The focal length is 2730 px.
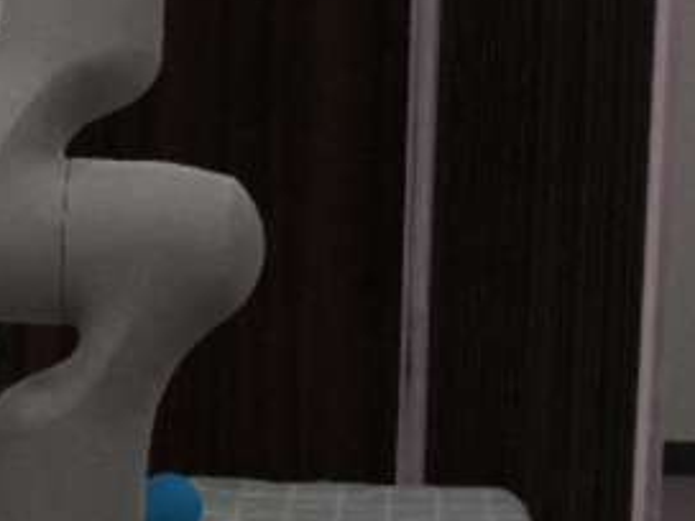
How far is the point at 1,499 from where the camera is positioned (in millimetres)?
1793

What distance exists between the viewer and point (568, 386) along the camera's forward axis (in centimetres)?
261.2

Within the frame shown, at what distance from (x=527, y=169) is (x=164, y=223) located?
960mm

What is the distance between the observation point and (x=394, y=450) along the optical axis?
290.9 cm

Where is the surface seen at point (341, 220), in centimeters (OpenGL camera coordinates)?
(-0.7, 4.1, -286.0)

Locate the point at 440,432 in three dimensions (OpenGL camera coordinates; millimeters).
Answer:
(97, -180, -2859)

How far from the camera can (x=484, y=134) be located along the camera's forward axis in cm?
274.8

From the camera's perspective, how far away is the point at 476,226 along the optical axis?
277.1cm

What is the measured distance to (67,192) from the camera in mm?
1767

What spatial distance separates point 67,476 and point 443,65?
1139 millimetres

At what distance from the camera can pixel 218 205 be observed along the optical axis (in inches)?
69.84

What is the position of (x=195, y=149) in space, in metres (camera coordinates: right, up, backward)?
(-0.157, 0.115, -2.817)

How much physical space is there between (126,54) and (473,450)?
1087mm

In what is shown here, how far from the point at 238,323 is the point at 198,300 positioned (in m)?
1.080

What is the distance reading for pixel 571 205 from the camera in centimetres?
259.5

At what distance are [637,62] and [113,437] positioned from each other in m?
0.861

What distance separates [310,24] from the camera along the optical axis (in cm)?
282.1
